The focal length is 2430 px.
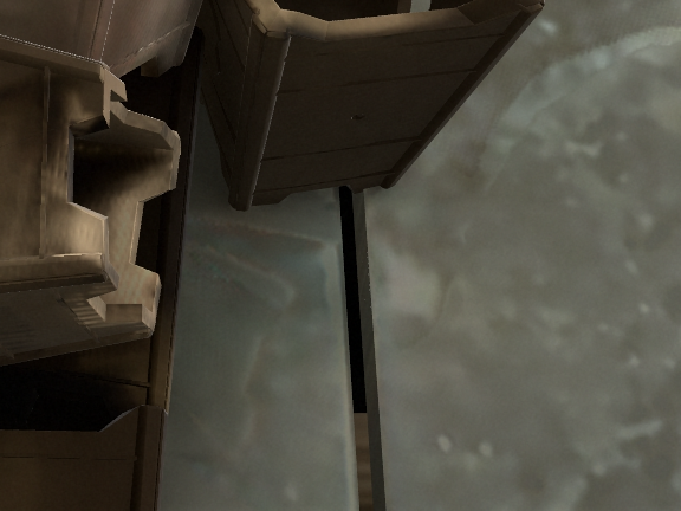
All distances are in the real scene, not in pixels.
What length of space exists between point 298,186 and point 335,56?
0.09m

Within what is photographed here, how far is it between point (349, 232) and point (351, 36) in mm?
167

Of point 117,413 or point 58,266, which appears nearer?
point 58,266

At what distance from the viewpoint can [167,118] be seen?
0.74 metres

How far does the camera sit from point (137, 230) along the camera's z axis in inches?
27.40

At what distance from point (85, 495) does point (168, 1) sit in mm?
149

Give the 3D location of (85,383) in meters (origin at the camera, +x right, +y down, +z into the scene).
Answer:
(-0.074, 0.037, 0.701)

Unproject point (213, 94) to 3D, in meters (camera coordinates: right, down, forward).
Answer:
(-0.042, -0.053, 0.793)

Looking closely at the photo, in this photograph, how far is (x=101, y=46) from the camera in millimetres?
682

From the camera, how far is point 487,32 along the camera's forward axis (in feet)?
2.38

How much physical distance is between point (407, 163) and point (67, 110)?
0.613 feet

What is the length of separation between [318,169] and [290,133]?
0.03 m

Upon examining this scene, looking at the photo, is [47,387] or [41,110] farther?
[47,387]

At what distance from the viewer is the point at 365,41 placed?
2.342ft

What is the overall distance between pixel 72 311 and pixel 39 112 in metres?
0.06

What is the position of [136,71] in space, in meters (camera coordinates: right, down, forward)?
(-0.062, -0.056, 0.740)

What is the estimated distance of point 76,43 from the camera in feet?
2.23

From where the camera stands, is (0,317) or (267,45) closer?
(0,317)

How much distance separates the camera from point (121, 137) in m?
0.70

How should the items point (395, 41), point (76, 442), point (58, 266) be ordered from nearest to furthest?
point (58, 266) < point (76, 442) < point (395, 41)

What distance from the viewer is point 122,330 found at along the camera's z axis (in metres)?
0.68

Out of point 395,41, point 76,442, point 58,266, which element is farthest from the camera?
point 395,41

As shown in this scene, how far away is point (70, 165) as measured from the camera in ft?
2.10
